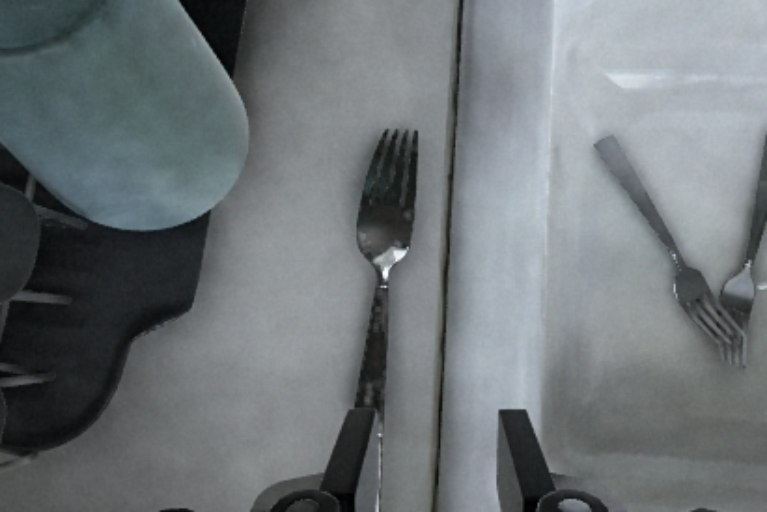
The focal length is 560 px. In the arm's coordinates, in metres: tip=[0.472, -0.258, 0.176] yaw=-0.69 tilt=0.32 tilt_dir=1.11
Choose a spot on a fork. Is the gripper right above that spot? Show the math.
Fork: pixel (695, 283)
Going straight down, the gripper lands at: (454, 400)
Gap right in the picture ≈ 0.182 m
Gap up in the picture ≈ 0.071 m
Picture right, in the arm's axes = (cos(yaw), sin(yaw)) = (cos(-0.69), sin(-0.69)) = (0.771, -0.637)
Picture up, in the arm's axes = (-sin(yaw), cos(yaw)) = (0.637, 0.771)
Move = gap right × picture right + gap up × picture up = 0.182 × (0.771, -0.637) + 0.071 × (0.637, 0.771) = (0.186, -0.061) m
Goal = tip + move = (0.472, -0.258) + (0.186, -0.061) = (0.658, -0.319) m
Distance to move = √(0.186² + (-0.061)²) = 0.196 m
Lined up (within 0.02 m)? 0.196 ≥ 0.02, so no
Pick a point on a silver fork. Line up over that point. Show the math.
Silver fork: pixel (392, 234)
Going straight down, the gripper lands at: (454, 400)
Gap right in the picture ≈ -0.027 m
Gap up in the picture ≈ 0.074 m
Picture right, in the arm's axes = (cos(yaw), sin(yaw)) = (cos(-0.69), sin(-0.69)) = (0.771, -0.637)
Picture up, in the arm's axes = (-sin(yaw), cos(yaw)) = (0.637, 0.771)
Move = gap right × picture right + gap up × picture up = -0.027 × (0.771, -0.637) + 0.074 × (0.637, 0.771) = (0.026, 0.074) m
Goal = tip + move = (0.472, -0.258) + (0.026, 0.074) = (0.498, -0.184) m
Distance to move = √(0.026² + 0.074²) = 0.078 m
Lined up already (within 0.02 m)? 0.078 ≥ 0.02, so no
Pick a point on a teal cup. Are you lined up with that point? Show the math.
Teal cup: pixel (105, 133)
Going straight down, the gripper lands at: (454, 400)
Gap right in the picture ≈ -0.096 m
Gap up in the picture ≈ 0.084 m
Picture right, in the arm's axes = (cos(yaw), sin(yaw)) = (cos(-0.69), sin(-0.69)) = (0.771, -0.637)
Picture up, in the arm's axes = (-sin(yaw), cos(yaw)) = (0.637, 0.771)
Move = gap right × picture right + gap up × picture up = -0.096 × (0.771, -0.637) + 0.084 × (0.637, 0.771) = (-0.021, 0.126) m
Goal = tip + move = (0.472, -0.258) + (-0.021, 0.126) = (0.451, -0.132) m
Distance to move = √((-0.021)² + 0.126²) = 0.128 m
Lined up (within 0.02 m)? 0.128 ≥ 0.02, so no
